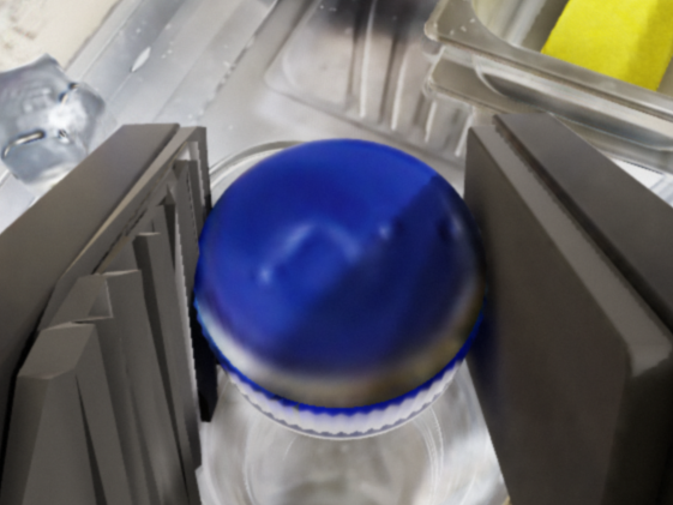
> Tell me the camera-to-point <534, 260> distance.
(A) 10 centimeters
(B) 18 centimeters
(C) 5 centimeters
(C)
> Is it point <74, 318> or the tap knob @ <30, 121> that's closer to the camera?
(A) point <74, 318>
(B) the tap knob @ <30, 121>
(A)
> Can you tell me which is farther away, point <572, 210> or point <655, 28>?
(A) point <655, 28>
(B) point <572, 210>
(A)
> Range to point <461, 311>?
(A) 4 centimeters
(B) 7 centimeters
(B)
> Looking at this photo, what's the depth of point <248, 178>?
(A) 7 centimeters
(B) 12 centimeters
(A)
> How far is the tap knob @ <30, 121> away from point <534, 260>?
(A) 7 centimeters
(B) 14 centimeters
(B)
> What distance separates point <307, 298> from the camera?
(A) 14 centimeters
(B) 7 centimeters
(B)
